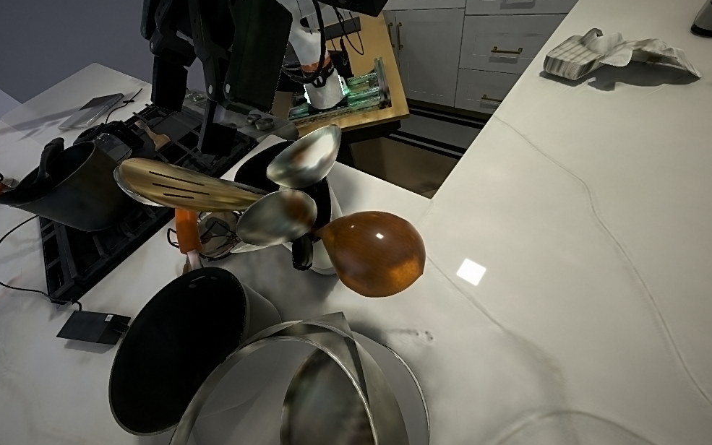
1. is the steel spoon at (324, 141) further away than 24 cm from cam
No
2. What distance is the slotted turner at (177, 180) from the camera at, in cm? Number only.
21.1
3. Relative to the camera, is the striped cloth at (654, 48) farther off than the serving spoon at (284, 217)?
Yes
4. Check whether the distance from the camera to the grey rectangular slab at (93, 114) is below 53 cm.
No
5. Given 41 cm, is the brown ladle at (353, 248) nearer the camera than that?
Yes
6. How far does the camera sit from the point at (448, 272), in cm? Number only.
34.6
